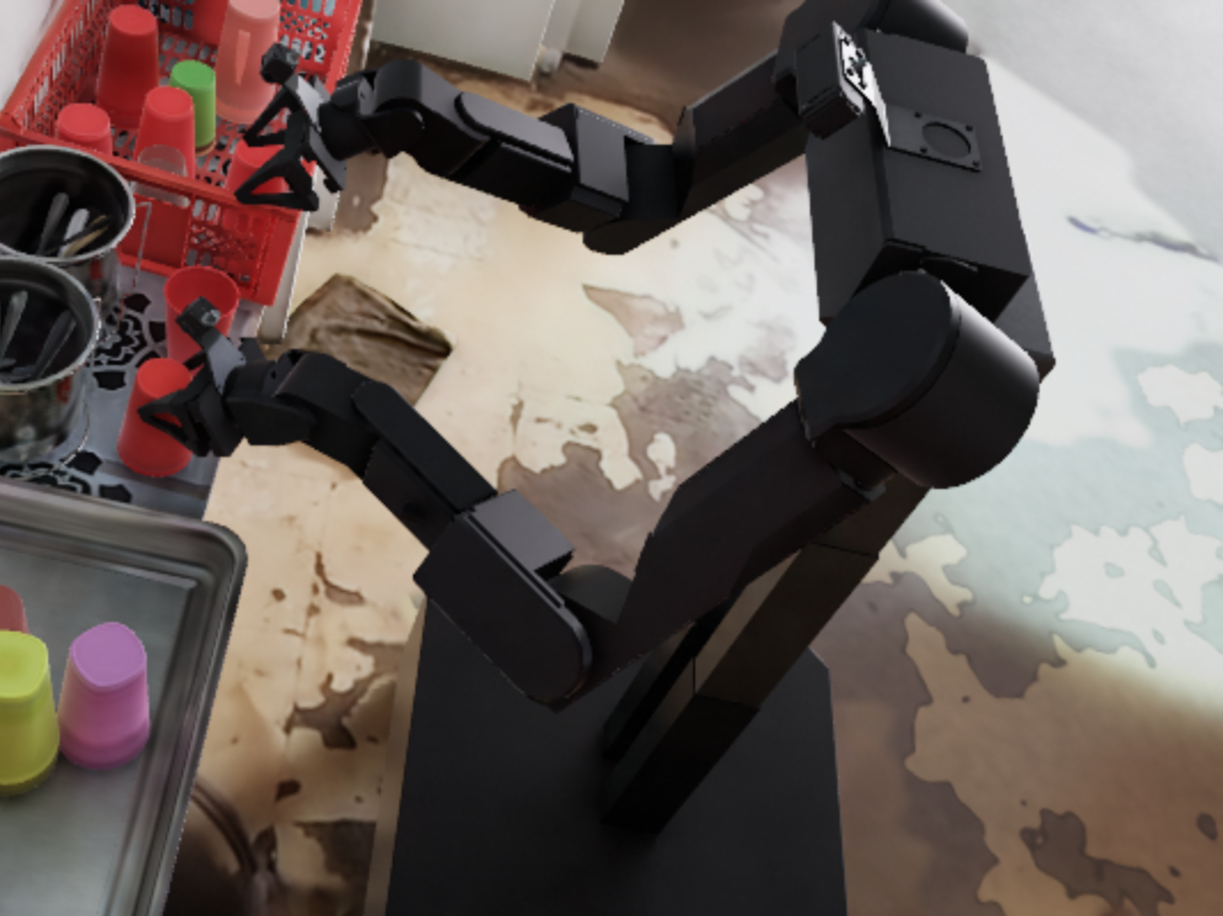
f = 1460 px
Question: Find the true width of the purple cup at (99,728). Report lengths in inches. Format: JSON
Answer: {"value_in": 2.8}

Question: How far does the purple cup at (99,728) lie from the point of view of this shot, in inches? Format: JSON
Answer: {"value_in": 47.1}

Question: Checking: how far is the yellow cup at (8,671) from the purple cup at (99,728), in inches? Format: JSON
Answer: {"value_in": 4.4}

